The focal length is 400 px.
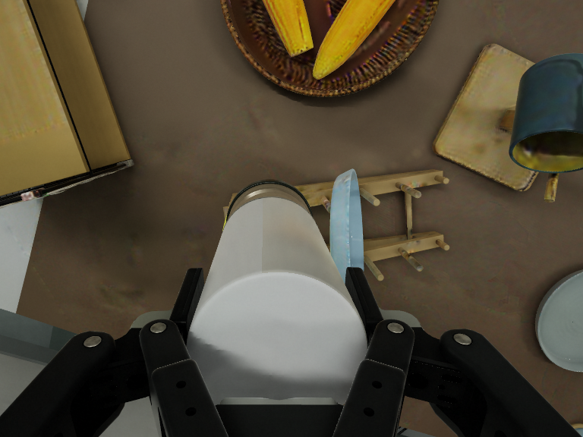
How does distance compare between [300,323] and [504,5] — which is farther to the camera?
[504,5]

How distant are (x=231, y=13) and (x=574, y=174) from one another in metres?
0.553

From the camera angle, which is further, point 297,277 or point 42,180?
point 42,180

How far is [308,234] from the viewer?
0.592ft

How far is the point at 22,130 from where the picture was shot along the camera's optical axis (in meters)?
0.408

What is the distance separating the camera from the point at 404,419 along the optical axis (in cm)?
72.2

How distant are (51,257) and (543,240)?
0.766m

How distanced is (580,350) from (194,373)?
0.811 metres

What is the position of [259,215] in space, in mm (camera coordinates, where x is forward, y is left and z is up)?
(198, 16, 1)

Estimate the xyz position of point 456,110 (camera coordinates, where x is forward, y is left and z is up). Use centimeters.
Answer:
(58.3, -23.2, 15.3)

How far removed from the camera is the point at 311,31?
0.544 m

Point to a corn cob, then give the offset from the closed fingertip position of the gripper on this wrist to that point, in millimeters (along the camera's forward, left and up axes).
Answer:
(363, 14), offset (324, -96, 278)

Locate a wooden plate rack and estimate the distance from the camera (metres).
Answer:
(395,248), 0.596 metres

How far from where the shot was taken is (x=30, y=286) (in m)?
0.610

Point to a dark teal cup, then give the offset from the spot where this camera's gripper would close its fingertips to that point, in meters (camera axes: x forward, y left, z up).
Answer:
[546,121], offset (0.218, -0.247, 0.120)

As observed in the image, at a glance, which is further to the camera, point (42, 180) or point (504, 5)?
point (504, 5)

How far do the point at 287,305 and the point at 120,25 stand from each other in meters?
0.545

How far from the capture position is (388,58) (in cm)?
55.2

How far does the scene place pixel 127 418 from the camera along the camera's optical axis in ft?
4.253

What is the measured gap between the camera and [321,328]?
133 mm
